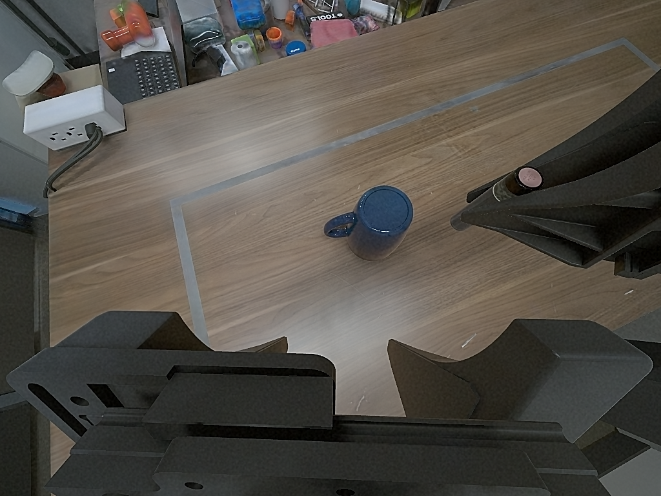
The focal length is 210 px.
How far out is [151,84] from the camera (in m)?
0.595

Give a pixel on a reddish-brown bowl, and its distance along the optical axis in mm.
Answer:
(56, 87), 786 mm

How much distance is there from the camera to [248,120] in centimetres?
42.7

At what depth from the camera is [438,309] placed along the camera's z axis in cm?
32.0

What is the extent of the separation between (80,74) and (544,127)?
1574 mm

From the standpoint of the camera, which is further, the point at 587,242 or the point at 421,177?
the point at 421,177

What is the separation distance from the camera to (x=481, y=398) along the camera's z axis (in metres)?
0.061

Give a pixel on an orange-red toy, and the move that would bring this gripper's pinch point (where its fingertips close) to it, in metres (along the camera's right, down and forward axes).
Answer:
(125, 36), offset (-0.615, -0.698, 0.465)

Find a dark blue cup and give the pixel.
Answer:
[377,209]

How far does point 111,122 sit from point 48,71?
82.7 centimetres

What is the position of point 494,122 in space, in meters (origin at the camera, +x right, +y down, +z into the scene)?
(0.328, -0.252, 0.417)

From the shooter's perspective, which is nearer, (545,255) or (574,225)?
(574,225)

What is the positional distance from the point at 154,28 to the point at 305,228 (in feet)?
2.975

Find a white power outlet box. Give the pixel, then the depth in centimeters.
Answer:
(85, 106), 38.2 centimeters

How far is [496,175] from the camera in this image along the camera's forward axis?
0.383 meters

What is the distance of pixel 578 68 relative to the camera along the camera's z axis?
453 mm

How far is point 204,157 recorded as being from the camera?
0.403 meters

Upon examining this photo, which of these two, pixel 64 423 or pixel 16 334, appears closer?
pixel 64 423

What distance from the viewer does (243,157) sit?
403 millimetres

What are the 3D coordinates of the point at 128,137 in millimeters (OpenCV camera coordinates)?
(-408, -222, 420)

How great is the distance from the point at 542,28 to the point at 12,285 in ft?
7.887
